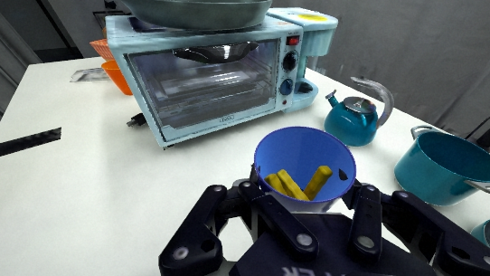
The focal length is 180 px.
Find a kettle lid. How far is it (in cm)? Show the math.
Position in the image: (362, 107)
Edge pixels: (343, 101), (375, 109)
Span in the image = √((375 − 343)² + (109 − 101)²) = 33 px
Actual span ≈ 6.8 cm
Distance = focal length × actual span ÷ span in the image = 180 × 6.8 ÷ 33 = 37.1 cm
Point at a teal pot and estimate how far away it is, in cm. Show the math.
Position in the image: (448, 167)
Edge pixels: (442, 206), (470, 142)
Span in the image = √((470 − 442)² + (206 − 142)²) = 70 px
Actual span ≈ 12.5 cm
Distance = focal length × actual span ÷ span in the image = 180 × 12.5 ÷ 70 = 32.1 cm
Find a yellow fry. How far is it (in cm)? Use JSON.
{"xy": [313, 188], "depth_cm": 17.1}
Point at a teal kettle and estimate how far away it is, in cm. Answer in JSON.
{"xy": [344, 118], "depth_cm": 38.5}
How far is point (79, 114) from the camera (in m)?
0.445
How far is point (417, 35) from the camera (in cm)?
79.5
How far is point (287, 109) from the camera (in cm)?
47.9
